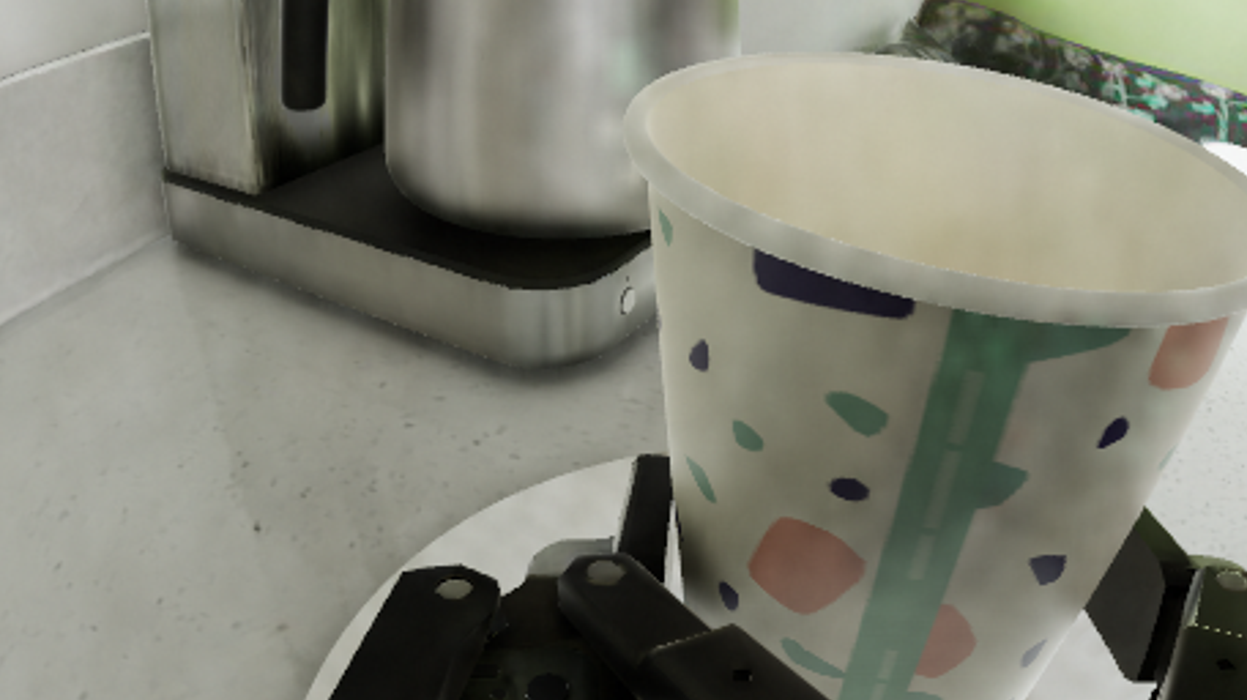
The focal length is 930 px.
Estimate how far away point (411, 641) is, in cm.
9.5
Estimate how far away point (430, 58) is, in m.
0.306
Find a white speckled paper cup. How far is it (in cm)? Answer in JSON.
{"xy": [857, 315], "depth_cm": 8.8}
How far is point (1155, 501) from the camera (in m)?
0.303
